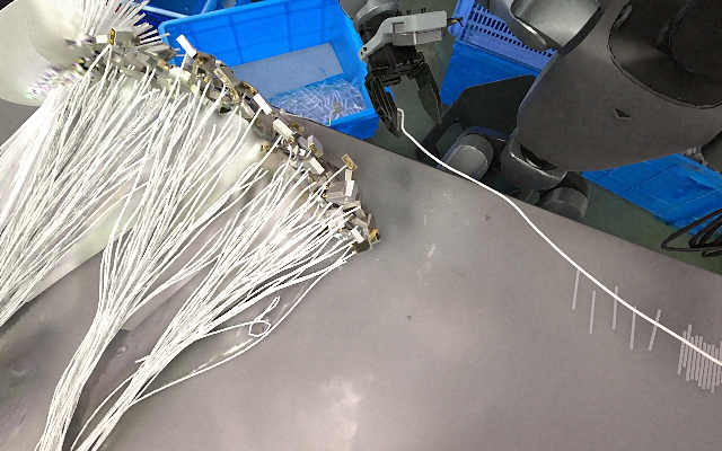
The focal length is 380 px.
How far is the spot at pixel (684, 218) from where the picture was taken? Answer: approx. 1.513 m
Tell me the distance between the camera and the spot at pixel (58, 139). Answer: approx. 0.588 m
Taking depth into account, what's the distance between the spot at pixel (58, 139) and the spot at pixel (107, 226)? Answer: approx. 0.152 m
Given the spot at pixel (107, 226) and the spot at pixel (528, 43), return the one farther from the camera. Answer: the spot at pixel (107, 226)
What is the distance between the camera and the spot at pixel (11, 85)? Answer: approx. 0.578 m
